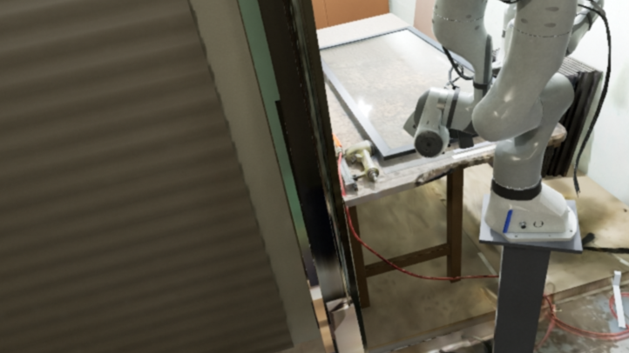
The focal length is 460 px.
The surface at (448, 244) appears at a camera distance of 200cm.
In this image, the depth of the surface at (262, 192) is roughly 153cm.
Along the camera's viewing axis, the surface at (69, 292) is 156cm out.
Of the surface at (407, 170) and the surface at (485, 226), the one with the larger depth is the surface at (407, 170).
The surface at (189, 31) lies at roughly 120cm from the camera.
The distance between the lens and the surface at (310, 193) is 126cm.
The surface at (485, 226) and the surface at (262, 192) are 70cm apart.
